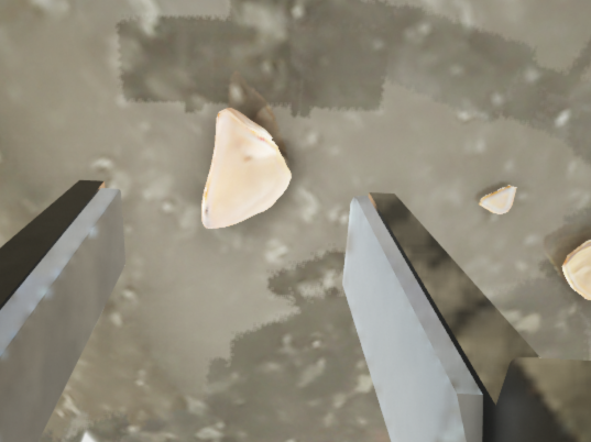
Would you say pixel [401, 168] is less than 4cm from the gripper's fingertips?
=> no
